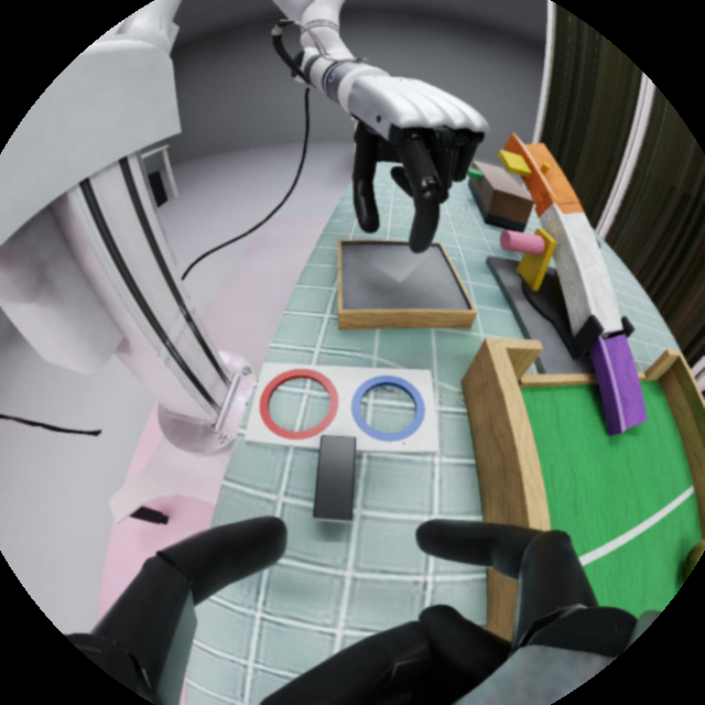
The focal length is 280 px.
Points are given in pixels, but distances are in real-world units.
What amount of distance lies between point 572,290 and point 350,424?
23.9cm

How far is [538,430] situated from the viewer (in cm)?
17.2

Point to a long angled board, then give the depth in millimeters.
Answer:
(528, 167), 223 millimeters

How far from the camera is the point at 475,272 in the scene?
294 millimetres

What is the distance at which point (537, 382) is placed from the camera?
0.624ft

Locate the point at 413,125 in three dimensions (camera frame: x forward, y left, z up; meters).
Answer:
(0.122, -0.036, 0.133)

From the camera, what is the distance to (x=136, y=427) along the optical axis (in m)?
0.881

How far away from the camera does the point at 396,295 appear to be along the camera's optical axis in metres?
0.250

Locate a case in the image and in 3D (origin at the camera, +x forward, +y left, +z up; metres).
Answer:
(511, 215), at (0.361, -0.257, 0.221)

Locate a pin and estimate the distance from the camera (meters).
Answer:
[506, 239], 0.228 meters

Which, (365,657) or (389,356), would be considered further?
(389,356)

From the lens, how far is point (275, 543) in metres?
0.075

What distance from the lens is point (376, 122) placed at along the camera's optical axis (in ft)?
0.461

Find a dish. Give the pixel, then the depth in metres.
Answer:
(383,290), 0.258 metres

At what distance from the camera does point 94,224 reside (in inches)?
5.28

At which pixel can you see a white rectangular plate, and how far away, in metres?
(340, 434), 0.173 metres

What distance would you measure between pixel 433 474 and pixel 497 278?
23.3 centimetres

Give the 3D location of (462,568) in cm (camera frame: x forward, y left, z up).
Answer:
(12.0, -6.5, -12.8)

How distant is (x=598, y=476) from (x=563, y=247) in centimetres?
21.2

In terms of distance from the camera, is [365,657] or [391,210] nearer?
[365,657]

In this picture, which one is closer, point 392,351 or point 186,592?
point 186,592

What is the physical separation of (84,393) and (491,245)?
173.8 cm
